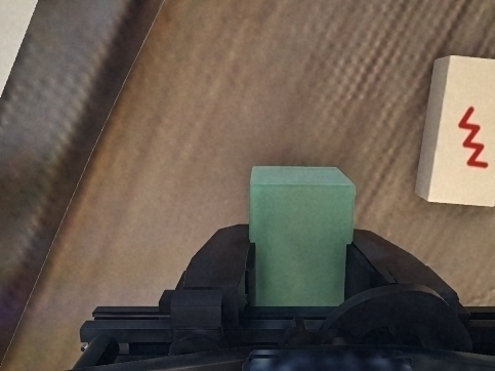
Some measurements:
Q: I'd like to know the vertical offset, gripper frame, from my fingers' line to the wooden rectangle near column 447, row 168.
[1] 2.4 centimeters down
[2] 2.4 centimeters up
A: [2] 2.4 centimeters up
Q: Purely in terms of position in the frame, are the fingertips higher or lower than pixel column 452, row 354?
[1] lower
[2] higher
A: [2] higher
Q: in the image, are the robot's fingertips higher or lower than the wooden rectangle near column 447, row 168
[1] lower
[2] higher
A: [1] lower
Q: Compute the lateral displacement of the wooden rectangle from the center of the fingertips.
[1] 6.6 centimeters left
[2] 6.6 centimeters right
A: [2] 6.6 centimeters right
